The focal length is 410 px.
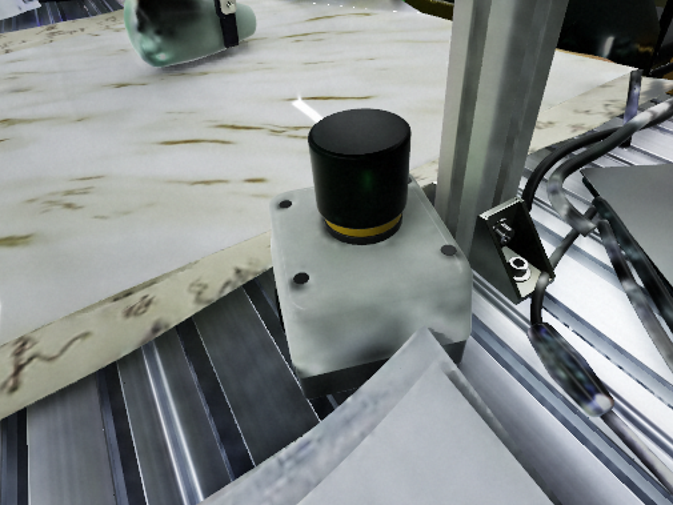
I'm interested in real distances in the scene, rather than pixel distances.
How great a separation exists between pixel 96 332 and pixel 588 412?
221mm

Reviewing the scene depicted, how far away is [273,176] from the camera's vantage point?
0.301 meters

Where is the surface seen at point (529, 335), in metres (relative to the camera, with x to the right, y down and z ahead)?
(0.086, 0.037, 0.182)

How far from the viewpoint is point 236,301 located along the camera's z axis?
22.0 cm

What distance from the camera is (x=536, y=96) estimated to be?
173 millimetres

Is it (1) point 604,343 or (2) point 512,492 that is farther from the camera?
(1) point 604,343

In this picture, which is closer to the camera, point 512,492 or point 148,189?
point 512,492

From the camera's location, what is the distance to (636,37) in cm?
101.2

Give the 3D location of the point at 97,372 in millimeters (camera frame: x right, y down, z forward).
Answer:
(-115, 58, 197)

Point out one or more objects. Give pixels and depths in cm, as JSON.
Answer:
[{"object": "stop switch box", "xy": [357, 273], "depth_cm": 14.7}, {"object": "beige calligraphy cloth", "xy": [25, 367], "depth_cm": 19.1}]

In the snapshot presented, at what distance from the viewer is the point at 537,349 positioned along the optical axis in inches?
6.96

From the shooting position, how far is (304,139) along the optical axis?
338mm

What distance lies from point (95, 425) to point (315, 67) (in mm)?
400

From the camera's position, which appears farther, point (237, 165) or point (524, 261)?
point (237, 165)

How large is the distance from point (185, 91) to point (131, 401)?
353mm

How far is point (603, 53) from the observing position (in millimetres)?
1085

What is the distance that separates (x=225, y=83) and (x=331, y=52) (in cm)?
13.1

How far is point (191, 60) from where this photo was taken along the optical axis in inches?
19.41
